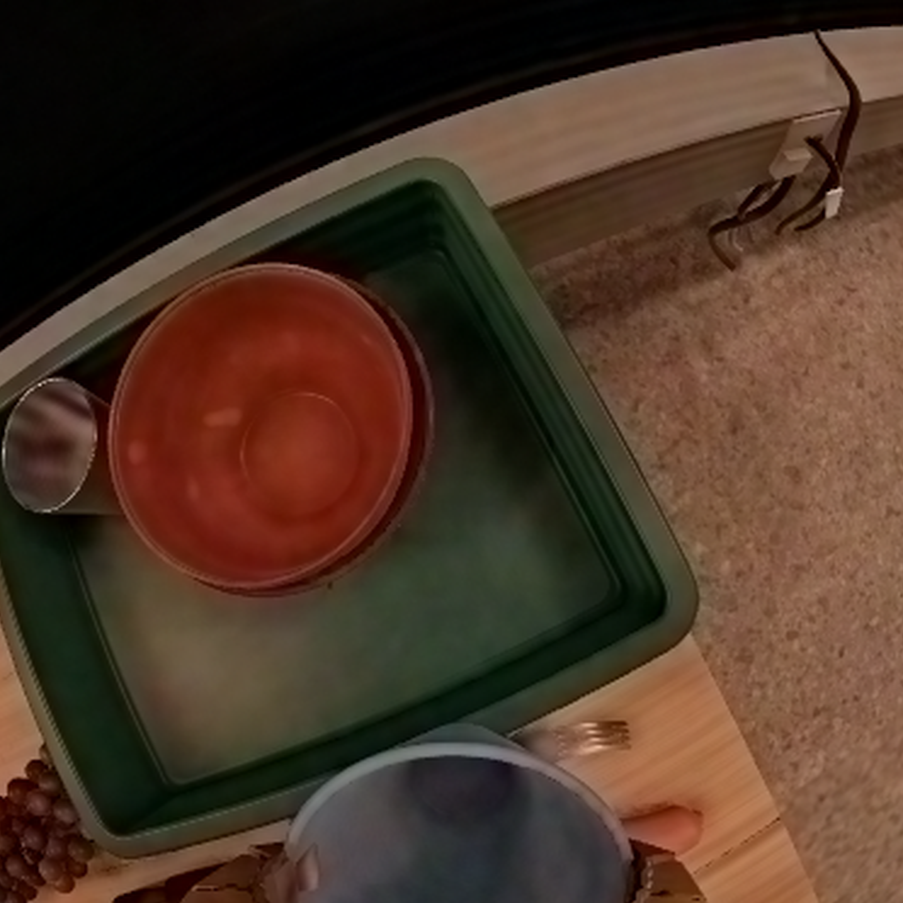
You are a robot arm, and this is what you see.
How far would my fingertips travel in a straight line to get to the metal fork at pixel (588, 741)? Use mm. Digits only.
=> 187
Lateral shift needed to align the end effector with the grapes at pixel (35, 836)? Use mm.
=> left by 281
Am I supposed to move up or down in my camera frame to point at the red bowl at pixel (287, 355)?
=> up
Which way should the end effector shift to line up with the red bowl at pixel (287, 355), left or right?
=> left
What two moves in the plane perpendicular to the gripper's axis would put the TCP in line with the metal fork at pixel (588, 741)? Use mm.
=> right by 66, down by 55
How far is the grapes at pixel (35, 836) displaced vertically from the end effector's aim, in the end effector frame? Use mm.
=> down by 148
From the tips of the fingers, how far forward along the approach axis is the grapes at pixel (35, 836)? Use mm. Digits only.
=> 127
